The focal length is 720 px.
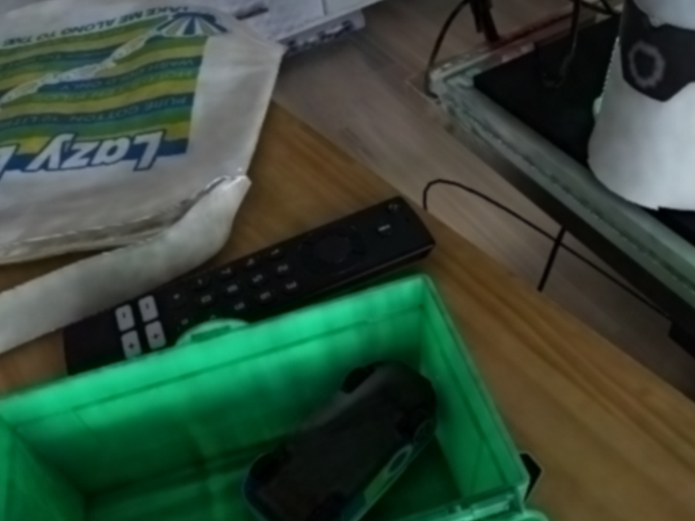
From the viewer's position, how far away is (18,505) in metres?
0.20

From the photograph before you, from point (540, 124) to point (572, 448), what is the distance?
448 millimetres

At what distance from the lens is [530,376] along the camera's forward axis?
0.26 m

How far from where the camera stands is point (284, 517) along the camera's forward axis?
206 mm

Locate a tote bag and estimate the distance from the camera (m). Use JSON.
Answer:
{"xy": [91, 105], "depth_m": 0.436}

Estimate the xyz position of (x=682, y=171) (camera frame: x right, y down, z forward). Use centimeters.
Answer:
(24.4, -6.5, 52.7)

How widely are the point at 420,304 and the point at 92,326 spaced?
14.3 centimetres

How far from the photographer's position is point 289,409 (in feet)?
0.81

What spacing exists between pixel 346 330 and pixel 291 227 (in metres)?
0.12

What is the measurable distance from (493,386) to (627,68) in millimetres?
347

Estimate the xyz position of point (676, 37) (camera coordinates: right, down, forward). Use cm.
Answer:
(21.3, -14.4, 46.8)

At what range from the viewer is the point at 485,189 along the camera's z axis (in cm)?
178.2

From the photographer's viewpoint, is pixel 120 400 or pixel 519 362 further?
pixel 519 362

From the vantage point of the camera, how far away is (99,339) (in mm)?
288

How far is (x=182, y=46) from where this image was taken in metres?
0.46

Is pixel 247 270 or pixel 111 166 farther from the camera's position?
pixel 111 166

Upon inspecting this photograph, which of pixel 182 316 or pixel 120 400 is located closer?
pixel 120 400

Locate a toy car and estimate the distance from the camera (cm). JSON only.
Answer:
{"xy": [314, 510], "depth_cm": 20.6}

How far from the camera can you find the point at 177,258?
0.32m
